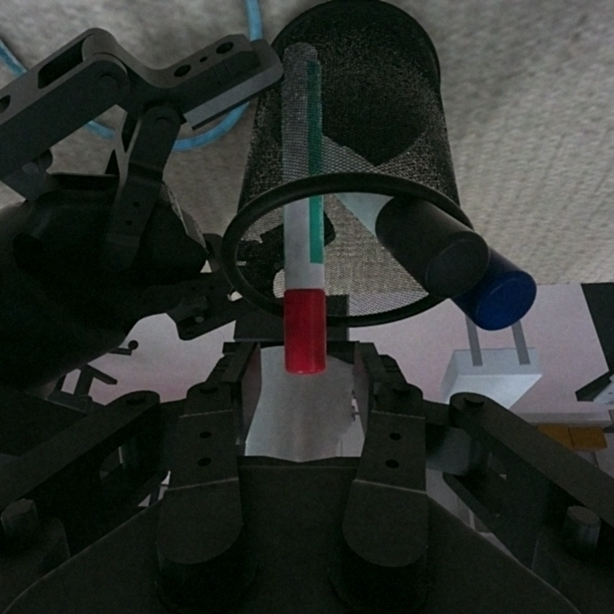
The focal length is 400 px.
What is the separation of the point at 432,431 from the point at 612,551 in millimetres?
44

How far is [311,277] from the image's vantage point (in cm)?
16.0

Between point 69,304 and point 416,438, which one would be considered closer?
point 416,438

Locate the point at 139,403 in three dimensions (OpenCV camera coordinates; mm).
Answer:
(-45, 26, 106)

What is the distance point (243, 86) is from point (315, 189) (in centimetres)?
5.6

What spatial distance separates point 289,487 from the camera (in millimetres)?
77

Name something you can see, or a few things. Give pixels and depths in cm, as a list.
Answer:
- white marker (311, 260): 16.0 cm
- light blue ring (186, 144): 22.9 cm
- black mesh pen cup (412, 71): 14.1 cm

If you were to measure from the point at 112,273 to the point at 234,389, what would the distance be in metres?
0.091

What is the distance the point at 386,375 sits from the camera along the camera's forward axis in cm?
12.4

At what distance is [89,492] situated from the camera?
88mm

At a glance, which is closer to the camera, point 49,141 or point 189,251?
point 49,141

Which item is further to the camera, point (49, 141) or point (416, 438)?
point (49, 141)

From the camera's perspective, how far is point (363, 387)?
5.18 inches

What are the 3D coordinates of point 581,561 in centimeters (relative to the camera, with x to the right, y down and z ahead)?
(4.7, 4.4, 6.8)

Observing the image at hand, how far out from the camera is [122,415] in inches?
3.95

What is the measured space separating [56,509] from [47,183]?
113 millimetres

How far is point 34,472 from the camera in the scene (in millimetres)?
80

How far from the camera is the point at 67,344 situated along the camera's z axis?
0.523 feet
